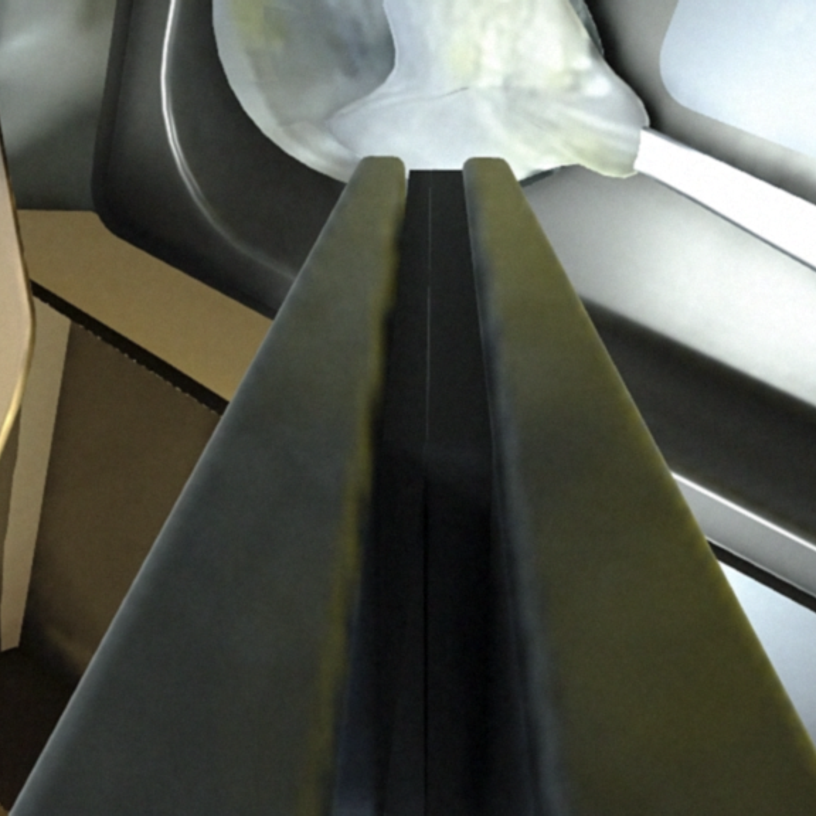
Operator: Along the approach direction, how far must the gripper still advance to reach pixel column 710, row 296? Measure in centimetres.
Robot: 20.6 centimetres
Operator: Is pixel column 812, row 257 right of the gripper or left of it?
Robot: Right
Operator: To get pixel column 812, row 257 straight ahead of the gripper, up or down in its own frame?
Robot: Down
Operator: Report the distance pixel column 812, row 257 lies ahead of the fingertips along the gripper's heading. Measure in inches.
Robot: 7.2 inches
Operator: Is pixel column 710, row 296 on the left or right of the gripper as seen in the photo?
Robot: Right
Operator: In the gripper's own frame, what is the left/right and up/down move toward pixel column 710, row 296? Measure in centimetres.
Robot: Right 8.9 centimetres, down 7.7 centimetres
